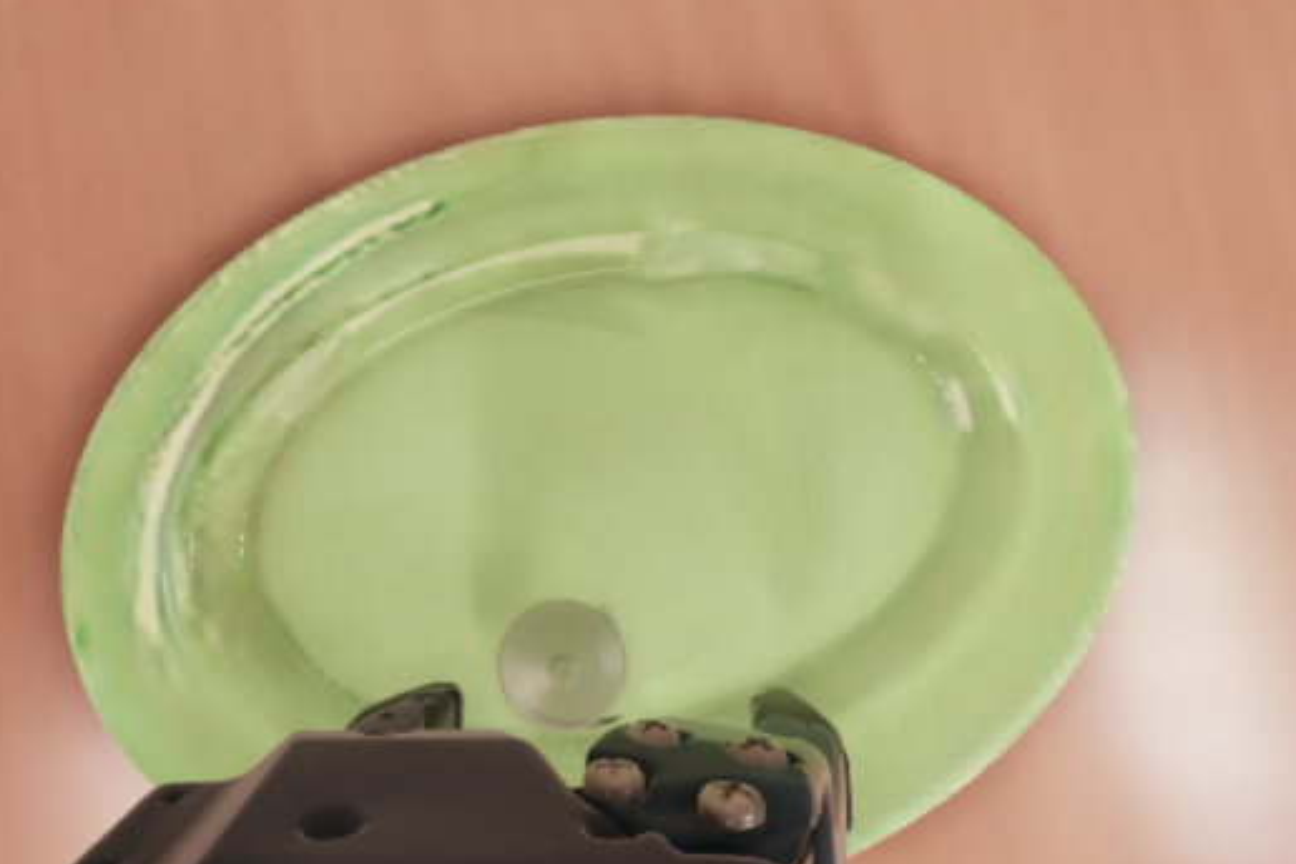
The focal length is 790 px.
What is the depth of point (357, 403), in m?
0.173
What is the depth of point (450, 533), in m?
0.171
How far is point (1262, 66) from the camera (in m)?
0.196
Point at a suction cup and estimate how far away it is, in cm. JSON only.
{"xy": [573, 644], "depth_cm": 16.7}
